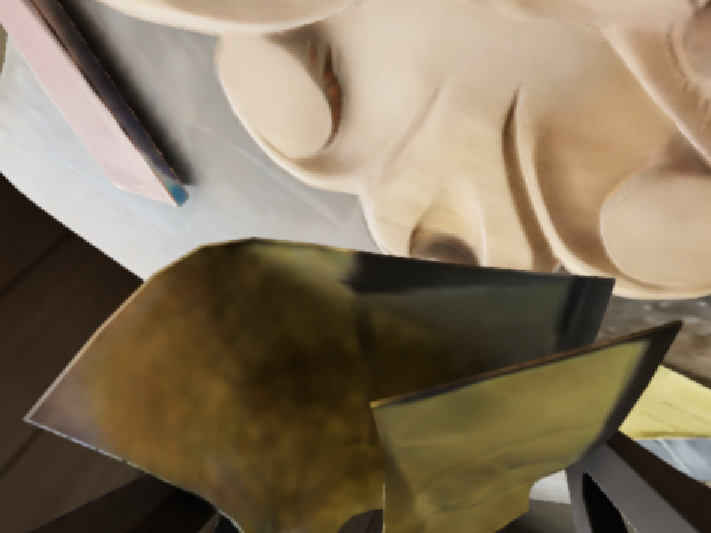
* **the small pink sanding block at column 30, row 20 to point column 167, row 156 straight line:** 6.3 cm.
* **depth difference (point column 167, row 156 farther than point column 221, row 404):** 15.0 cm.
* **point column 435, row 56 range from camera:** 10.4 cm.
